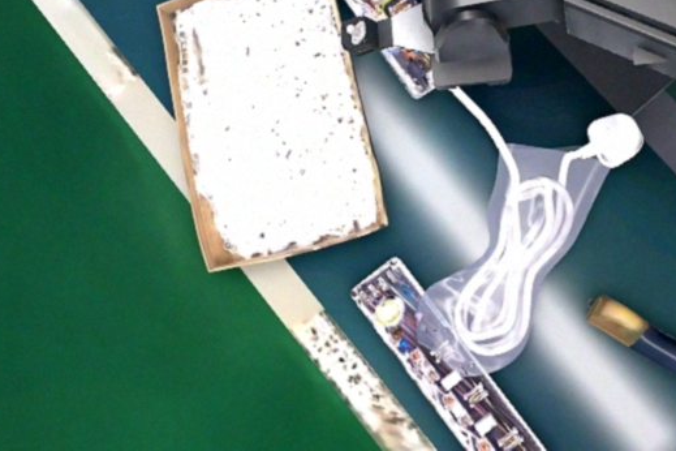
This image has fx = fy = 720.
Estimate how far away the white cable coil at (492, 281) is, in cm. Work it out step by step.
Real size ≈ 24.5 cm
Edges: (445, 362), (572, 146)
Size in the image = √((572 - 445)² + (362 - 146)²) = 251 px
Distance = focal length · real size / size in the image = 720 · 24.5 / 251 = 70.3 cm
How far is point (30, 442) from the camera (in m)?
0.76
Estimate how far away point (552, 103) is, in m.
0.75
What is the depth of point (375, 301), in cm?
72.2
